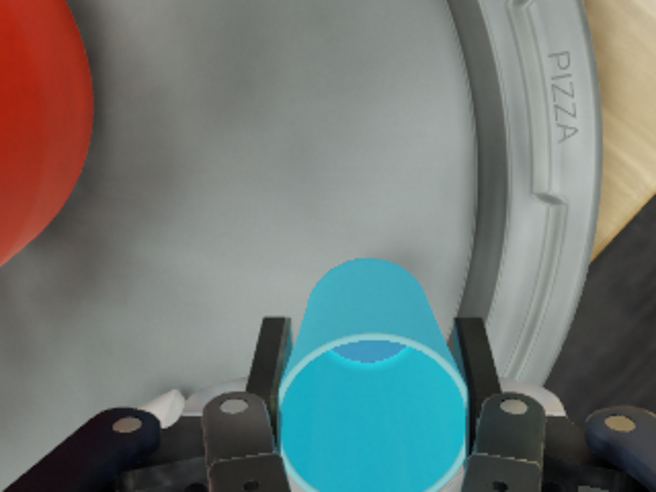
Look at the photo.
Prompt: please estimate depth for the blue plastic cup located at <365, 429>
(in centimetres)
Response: The blue plastic cup located at <365, 429> sits about 21.1 cm away.

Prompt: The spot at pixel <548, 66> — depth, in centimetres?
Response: The depth is 21.5 cm.

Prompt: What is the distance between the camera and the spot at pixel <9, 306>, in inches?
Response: I'd say 10.2 in.

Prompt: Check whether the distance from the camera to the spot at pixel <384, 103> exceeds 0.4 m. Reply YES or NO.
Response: NO.

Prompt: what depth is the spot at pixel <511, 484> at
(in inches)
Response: Maybe 5.4 in.

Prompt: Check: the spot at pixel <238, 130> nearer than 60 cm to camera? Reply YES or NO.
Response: YES.

